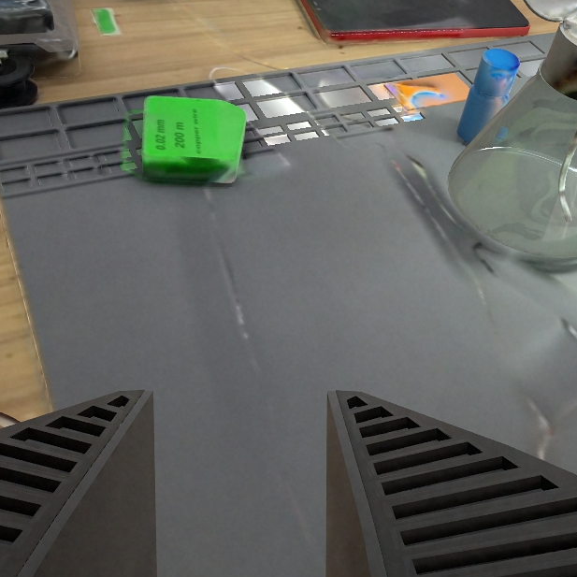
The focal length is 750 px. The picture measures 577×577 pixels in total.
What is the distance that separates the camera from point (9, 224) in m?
0.32

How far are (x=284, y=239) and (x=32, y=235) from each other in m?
0.11

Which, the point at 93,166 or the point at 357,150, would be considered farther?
the point at 357,150

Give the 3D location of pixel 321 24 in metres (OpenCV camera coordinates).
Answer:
(0.020, -0.160, 0.453)

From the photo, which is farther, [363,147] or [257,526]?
[363,147]

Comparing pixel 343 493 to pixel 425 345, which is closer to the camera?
pixel 343 493

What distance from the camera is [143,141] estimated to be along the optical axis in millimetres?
341

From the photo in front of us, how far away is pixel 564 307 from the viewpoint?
12.47 inches

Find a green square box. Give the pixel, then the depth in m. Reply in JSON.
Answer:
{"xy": [215, 148], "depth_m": 0.343}

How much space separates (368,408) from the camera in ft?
0.29

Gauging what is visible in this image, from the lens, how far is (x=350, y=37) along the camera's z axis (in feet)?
1.49

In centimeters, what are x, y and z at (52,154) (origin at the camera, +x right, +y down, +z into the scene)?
(-11.1, -6.3, 35.0)

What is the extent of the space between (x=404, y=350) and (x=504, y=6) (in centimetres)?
31.1

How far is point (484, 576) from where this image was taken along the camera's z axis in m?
0.05

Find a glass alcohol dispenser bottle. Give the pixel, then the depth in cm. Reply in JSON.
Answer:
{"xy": [574, 149], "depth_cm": 30.9}

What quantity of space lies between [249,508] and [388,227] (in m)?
0.15

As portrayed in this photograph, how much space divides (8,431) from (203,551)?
162 millimetres

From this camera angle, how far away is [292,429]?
261mm

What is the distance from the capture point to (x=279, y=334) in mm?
290
